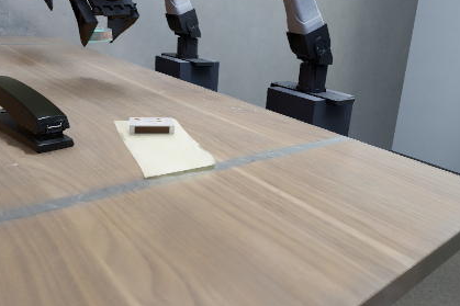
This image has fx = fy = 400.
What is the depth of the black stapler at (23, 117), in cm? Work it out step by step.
True size ≈ 5.7 cm
Edges: (12, 138), (39, 92)
Size in pixels = √((39 - 12)² + (138 - 92)²) = 53 px
Distance = focal length × true size / size in pixels = 400 × 5.7 / 53 = 43.0 cm
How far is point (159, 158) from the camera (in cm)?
43.3
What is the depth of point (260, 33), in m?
2.088
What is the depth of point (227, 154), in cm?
47.1
